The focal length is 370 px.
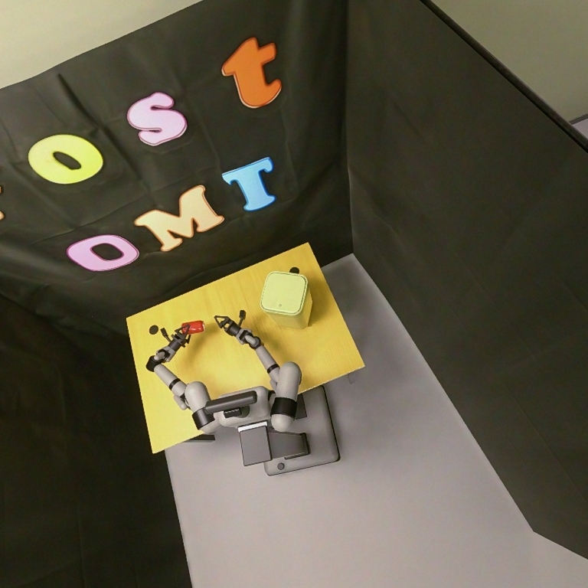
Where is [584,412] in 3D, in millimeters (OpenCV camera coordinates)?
(891, 363, 1149)

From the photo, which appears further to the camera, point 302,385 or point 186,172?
point 302,385

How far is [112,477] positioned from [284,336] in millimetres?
1181

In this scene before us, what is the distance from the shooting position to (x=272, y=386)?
5.586 feet

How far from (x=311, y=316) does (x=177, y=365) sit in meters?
0.791

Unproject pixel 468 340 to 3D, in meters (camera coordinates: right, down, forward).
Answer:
(0.802, 0.212, 1.718)

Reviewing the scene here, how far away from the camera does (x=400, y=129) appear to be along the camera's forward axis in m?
1.382

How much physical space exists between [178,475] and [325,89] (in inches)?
98.98

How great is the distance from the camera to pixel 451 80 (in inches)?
39.54

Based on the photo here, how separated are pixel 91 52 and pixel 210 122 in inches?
17.39

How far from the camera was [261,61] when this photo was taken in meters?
1.334

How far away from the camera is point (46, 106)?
1188 millimetres

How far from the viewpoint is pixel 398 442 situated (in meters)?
2.442

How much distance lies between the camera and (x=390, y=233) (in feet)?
6.686

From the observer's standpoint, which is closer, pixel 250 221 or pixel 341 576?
pixel 250 221

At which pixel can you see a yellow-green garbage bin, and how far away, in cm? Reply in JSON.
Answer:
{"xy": [287, 289], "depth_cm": 182.0}

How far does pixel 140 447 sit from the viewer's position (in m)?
2.366

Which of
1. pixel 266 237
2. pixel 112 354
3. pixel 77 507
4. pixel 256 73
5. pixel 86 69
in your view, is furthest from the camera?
pixel 112 354
